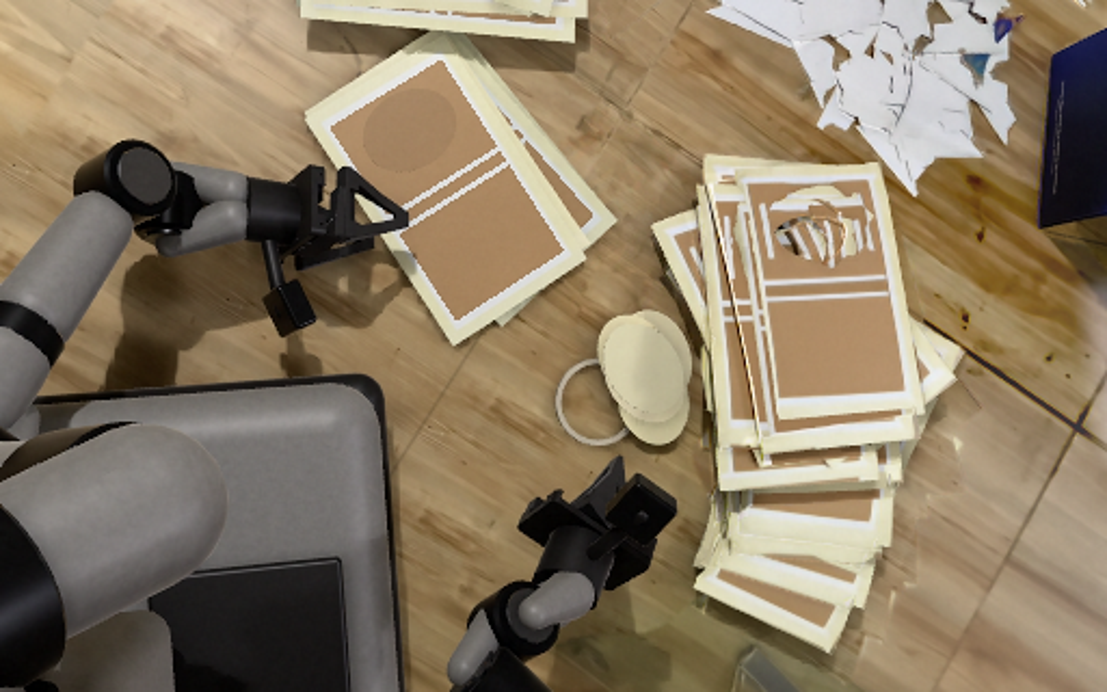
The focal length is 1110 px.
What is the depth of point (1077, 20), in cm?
122.8
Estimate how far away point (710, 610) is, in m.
1.14
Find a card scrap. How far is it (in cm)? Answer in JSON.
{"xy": [876, 63], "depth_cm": 118.4}
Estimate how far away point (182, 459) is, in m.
0.54
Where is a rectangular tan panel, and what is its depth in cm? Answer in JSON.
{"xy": [411, 139], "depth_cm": 108.9}
